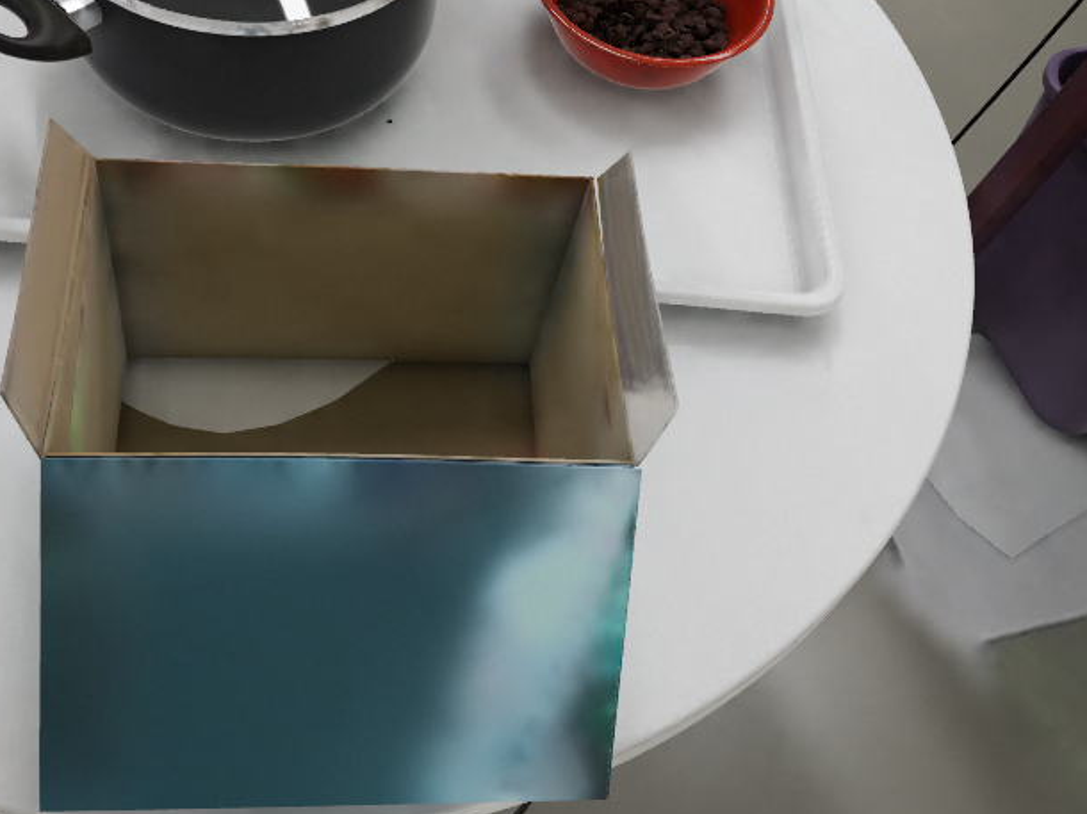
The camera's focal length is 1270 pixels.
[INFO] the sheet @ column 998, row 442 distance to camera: 65.0 inches
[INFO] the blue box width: 9.2 inches
